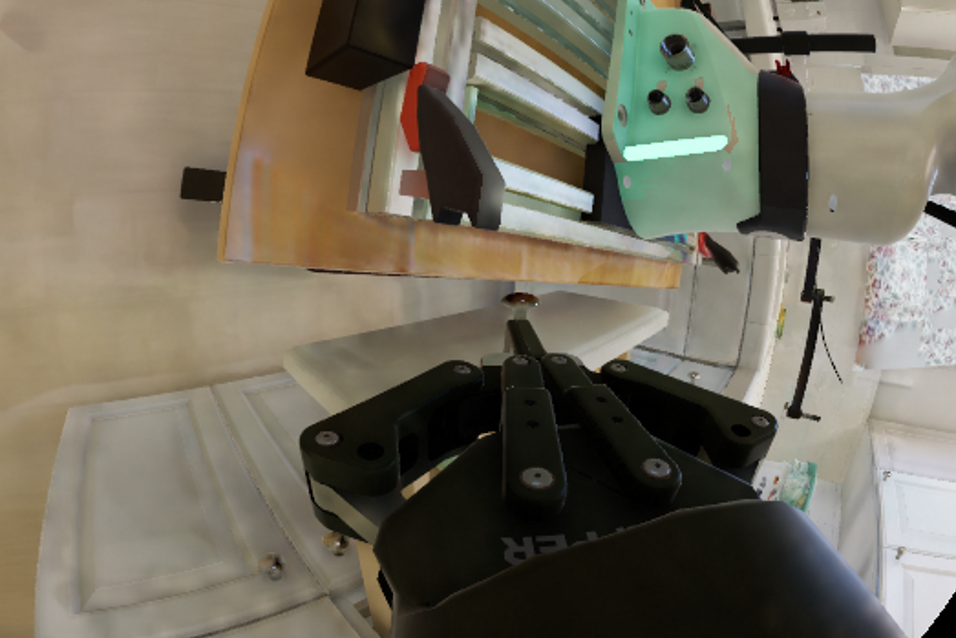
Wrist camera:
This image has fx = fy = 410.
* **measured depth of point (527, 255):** 11.6in
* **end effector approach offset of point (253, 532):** 5.3in
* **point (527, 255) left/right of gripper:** right
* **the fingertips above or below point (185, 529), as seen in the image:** above
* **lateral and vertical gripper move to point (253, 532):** left 10.5in, down 13.1in
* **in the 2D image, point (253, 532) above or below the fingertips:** below
